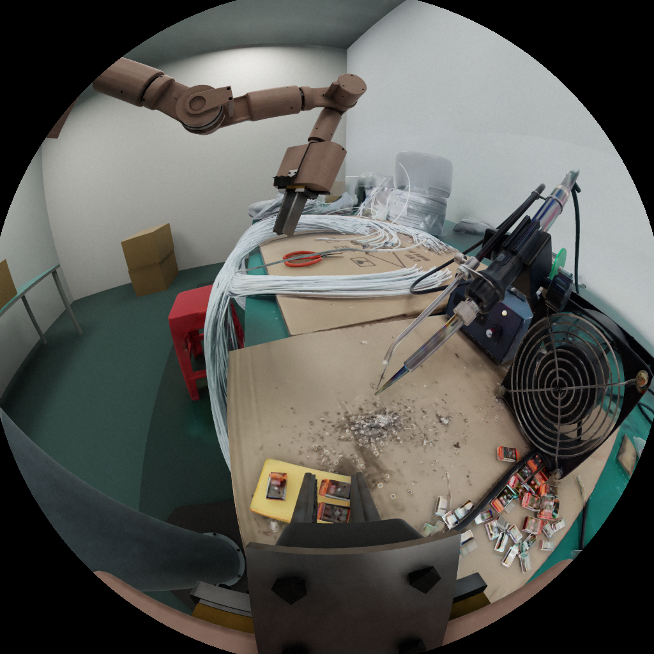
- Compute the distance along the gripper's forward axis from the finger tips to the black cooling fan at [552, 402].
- 0.2 in
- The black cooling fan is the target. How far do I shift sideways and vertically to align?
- 7.1 in to the right / 1.3 in up
